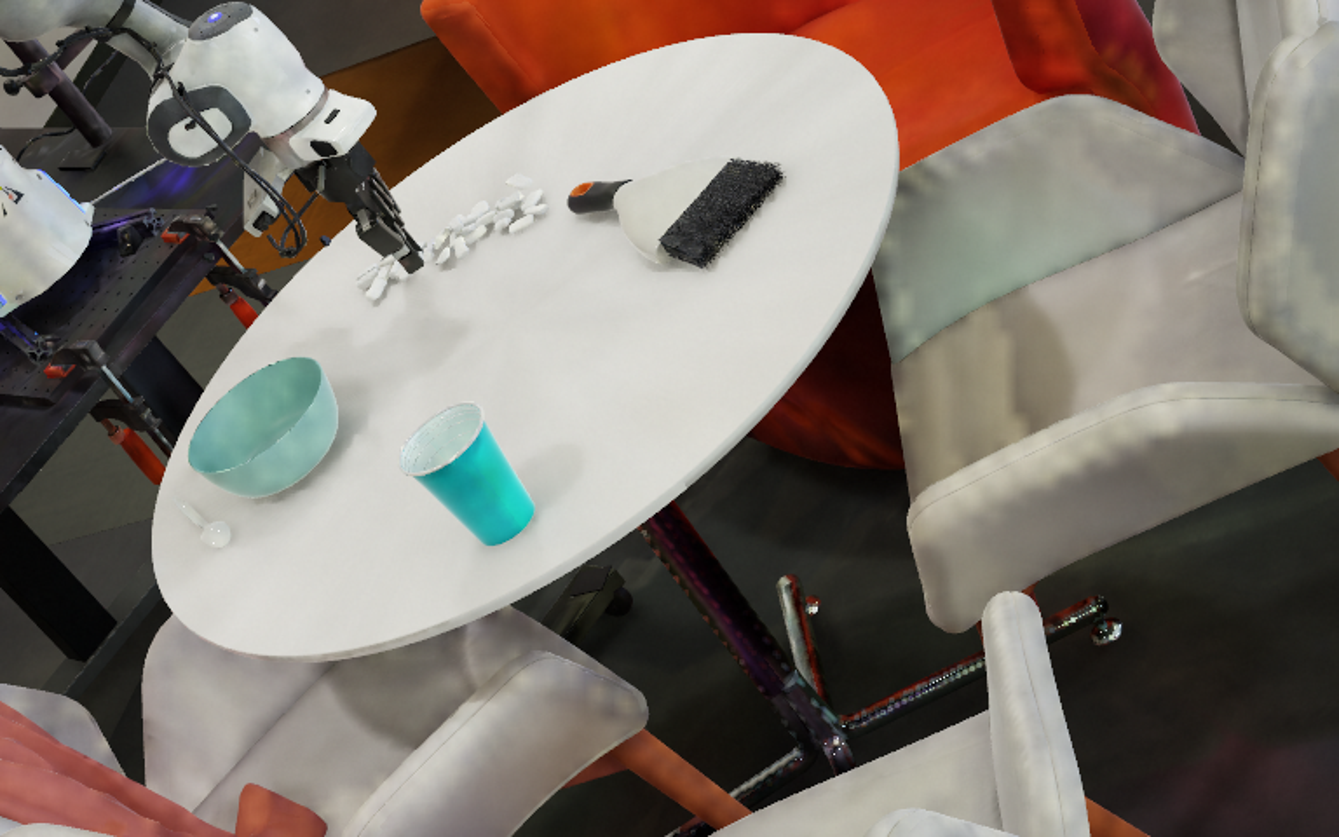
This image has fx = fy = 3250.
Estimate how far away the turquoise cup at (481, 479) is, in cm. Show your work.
Actual span ≈ 13.8 cm
Edges: (423, 421), (526, 524)
Apparent span = √((526 - 423)² + (524 - 421)²) = 146 px
Distance = focal length × actual span / apparent span = 3250 × 13.8 / 146 = 307.2 cm
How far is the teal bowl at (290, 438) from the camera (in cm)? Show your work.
Actual span ≈ 16.1 cm
Edges: (215, 484), (325, 374)
Apparent span = √((325 - 215)² + (484 - 374)²) = 156 px
Distance = focal length × actual span / apparent span = 3250 × 16.1 / 156 = 335.4 cm
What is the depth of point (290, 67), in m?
3.371
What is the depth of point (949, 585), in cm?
309.6
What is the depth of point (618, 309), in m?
3.290
